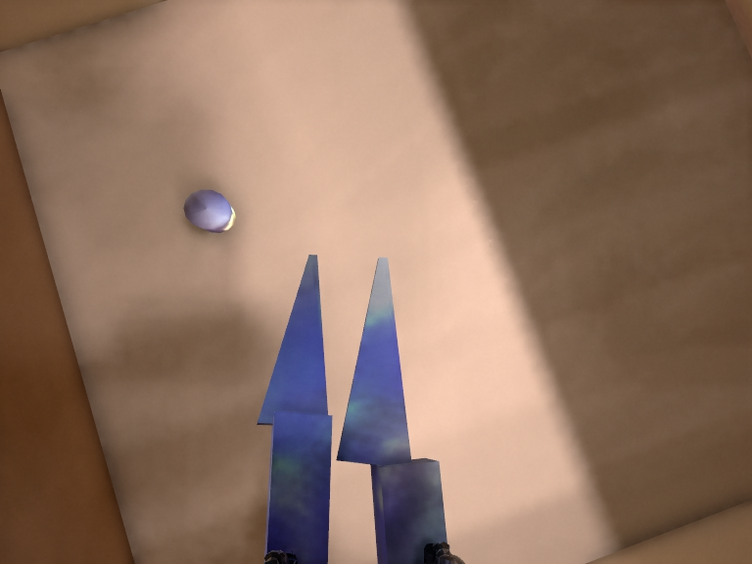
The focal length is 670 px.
* **sideways move to the small purple rounded knob at pixel (215, 216) (meters; use signs: + is right):** -0.05
* **the small purple rounded knob at pixel (215, 216) approach depth from fingertips (meters):** 0.18
* **wrist cam up-down from the gripper axis to the small purple rounded knob at pixel (215, 216) (meters; positive means down):** -0.01
